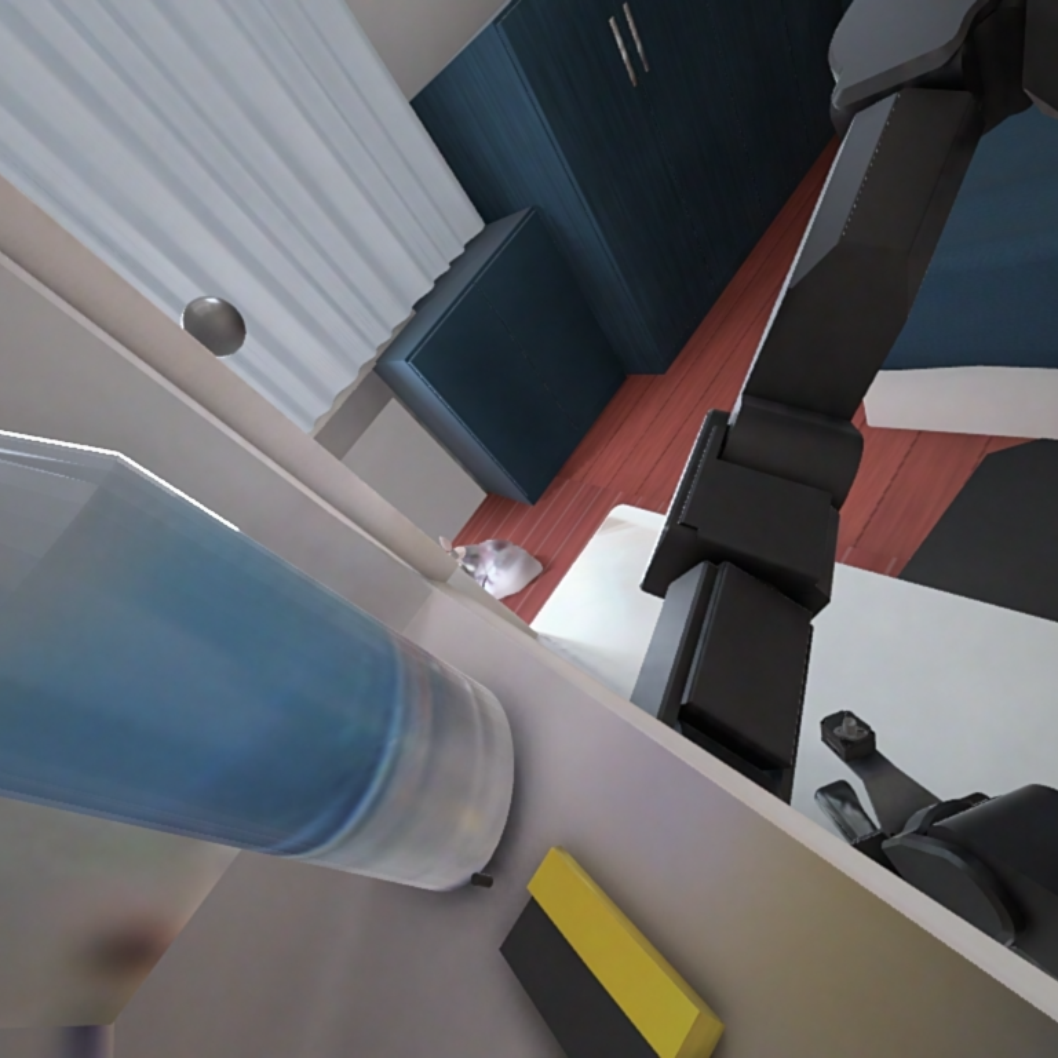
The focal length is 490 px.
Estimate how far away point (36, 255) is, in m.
0.152
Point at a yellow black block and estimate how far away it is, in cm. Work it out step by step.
Position in the image: (573, 977)
Edges: (548, 1027), (646, 938)
Size in the image = sqrt((646 - 548)**2 + (1027 - 938)**2) = 132 px
True size ~ 3.0 cm
Distance = focal length * true size / size in the image = 490 * 3.0 / 132 = 11.1 cm
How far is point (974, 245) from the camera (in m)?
1.016
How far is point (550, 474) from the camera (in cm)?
227.1
